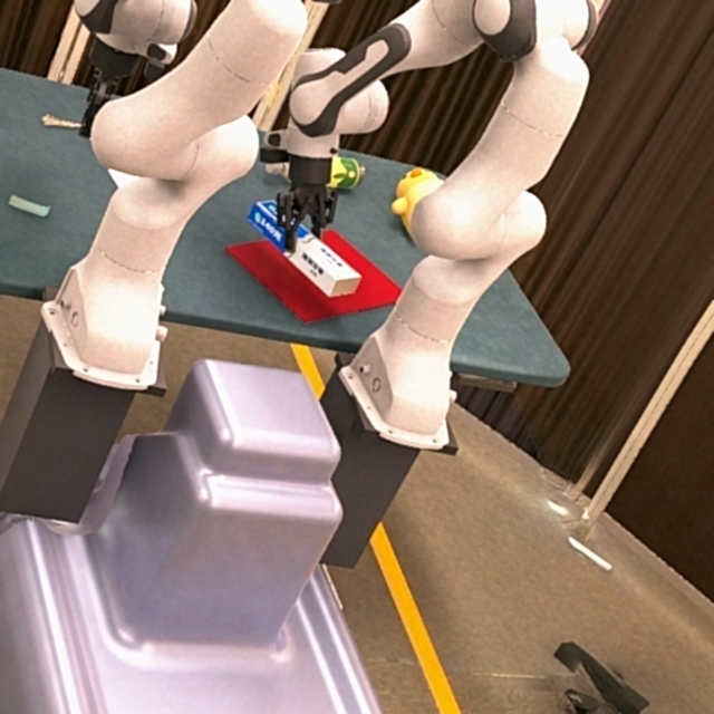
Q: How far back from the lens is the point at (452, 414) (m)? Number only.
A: 3.98
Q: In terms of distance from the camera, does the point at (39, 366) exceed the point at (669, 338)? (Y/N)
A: N
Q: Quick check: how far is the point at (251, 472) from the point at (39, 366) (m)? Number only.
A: 0.37
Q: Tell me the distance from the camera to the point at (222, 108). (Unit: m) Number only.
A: 2.13
